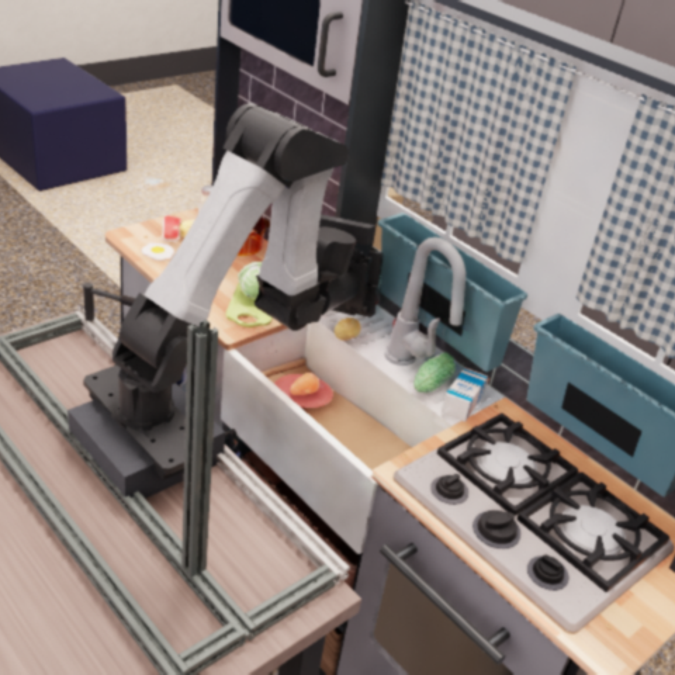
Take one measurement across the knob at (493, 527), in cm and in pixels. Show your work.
Physical span ~ 4.8 cm
Edges: (478, 527), (517, 527)
Span in pixels = 517 - 478 = 39 px
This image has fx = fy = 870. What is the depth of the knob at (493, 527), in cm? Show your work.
Depth = focal length * physical span / span in pixels = 870 * 4.8 / 39 = 107.1 cm
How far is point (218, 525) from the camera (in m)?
1.03
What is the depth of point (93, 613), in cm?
91.0
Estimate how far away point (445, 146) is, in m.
1.21
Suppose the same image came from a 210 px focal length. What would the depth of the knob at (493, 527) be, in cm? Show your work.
Depth = focal length * physical span / span in pixels = 210 * 4.8 / 39 = 25.8 cm
